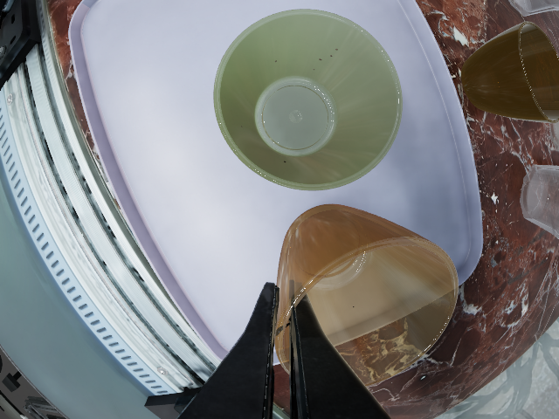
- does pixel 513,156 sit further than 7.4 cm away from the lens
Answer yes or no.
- yes
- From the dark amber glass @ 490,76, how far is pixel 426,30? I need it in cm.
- They're about 6 cm apart.
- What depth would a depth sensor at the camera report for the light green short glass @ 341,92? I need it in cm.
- 13 cm from the camera.
